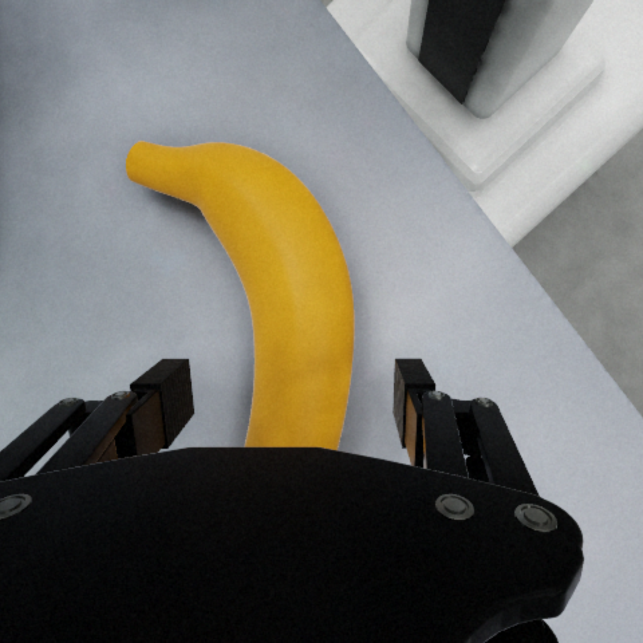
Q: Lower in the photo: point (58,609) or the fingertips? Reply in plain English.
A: In the photo, point (58,609) appears lower than the fingertips.
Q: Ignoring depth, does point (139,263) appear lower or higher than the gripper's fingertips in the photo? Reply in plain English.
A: Point (139,263) is higher in the photo.
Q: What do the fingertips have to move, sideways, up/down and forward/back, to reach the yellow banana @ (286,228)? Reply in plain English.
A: 0.5 cm to the left, 4.6 cm up and 3.6 cm forward in the hand's frame.
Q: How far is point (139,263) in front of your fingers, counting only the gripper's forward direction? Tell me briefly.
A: Looks like 7.2 cm.
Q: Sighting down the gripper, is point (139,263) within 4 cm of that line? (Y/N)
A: N
